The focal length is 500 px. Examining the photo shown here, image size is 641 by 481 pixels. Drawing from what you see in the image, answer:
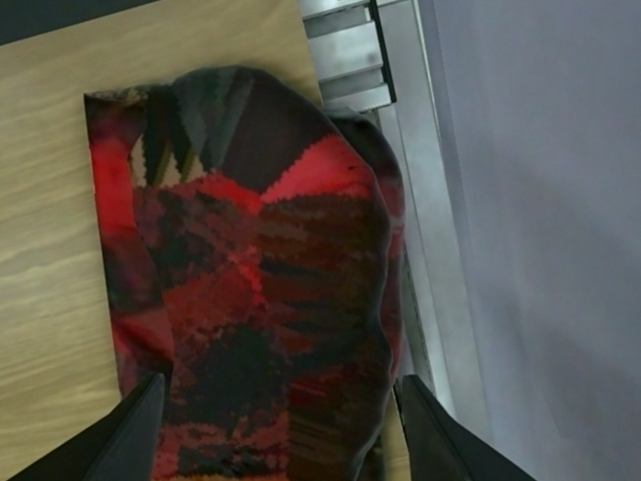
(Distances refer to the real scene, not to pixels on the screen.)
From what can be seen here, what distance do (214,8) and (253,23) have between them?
0.018m

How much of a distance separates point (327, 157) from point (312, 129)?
0.014 m

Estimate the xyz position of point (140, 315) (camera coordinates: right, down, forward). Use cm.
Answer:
(-9.1, 3.8, 24.7)

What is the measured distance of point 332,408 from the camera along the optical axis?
0.260 meters

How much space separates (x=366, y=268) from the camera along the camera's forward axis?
9.59 inches

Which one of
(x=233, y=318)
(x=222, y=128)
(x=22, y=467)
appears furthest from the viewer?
(x=22, y=467)

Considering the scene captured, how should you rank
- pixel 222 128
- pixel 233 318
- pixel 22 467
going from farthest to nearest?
pixel 22 467
pixel 233 318
pixel 222 128

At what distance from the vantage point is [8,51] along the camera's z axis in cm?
22.5

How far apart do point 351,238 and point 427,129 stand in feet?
0.327

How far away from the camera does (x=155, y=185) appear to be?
0.757 ft

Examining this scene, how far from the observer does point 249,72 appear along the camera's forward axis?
221 mm

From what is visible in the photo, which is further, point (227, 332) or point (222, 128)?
point (227, 332)

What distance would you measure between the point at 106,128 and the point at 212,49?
0.198 ft

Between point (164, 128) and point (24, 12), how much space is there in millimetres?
82

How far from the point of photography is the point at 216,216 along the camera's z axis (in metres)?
0.232

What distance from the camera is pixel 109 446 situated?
0.108 meters

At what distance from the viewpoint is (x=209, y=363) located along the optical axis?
9.98 inches

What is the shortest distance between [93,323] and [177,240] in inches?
2.74

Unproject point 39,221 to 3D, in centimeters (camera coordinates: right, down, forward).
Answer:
(-14.0, -0.9, 24.3)

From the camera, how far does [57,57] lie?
0.226m

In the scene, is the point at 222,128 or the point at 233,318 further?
the point at 233,318

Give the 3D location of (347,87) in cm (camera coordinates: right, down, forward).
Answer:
(1.3, -7.9, 26.0)

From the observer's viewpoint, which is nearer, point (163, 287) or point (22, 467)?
point (163, 287)
